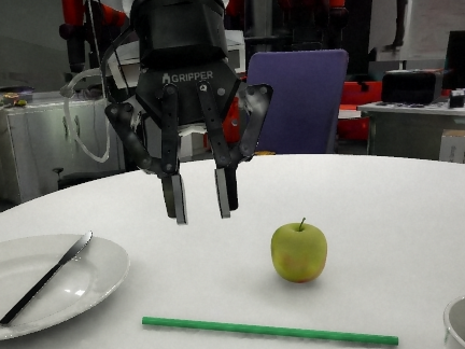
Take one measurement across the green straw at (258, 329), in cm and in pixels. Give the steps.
Real span ≈ 24.9 cm
Edges: (142, 320), (398, 341)
Span in the image = √((398 - 142)² + (341 - 320)²) = 257 px
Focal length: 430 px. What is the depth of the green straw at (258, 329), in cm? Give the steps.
Depth = focal length · real span / span in the image = 430 · 24.9 / 257 = 41.7 cm
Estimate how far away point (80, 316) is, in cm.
47.3
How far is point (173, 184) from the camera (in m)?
0.326
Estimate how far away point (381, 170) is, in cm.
101.6
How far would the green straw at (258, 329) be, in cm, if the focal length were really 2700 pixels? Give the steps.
Depth = focal length · real span / span in the image = 2700 · 24.9 / 257 = 261.6 cm
